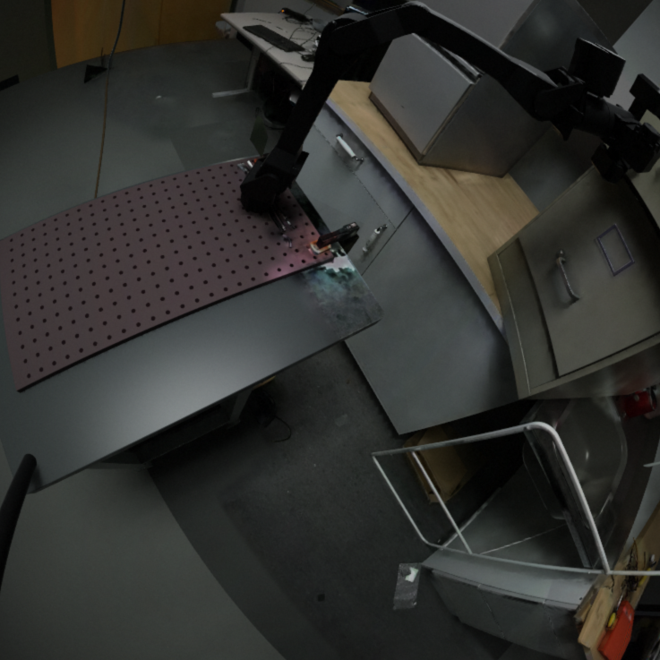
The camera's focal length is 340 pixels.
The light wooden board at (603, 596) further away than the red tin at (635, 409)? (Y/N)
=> N.
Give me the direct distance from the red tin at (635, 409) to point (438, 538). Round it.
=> Approx. 1.05 metres.
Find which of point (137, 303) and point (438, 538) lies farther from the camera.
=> Point (438, 538).
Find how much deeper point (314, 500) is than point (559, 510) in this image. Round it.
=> Approx. 0.57 metres.
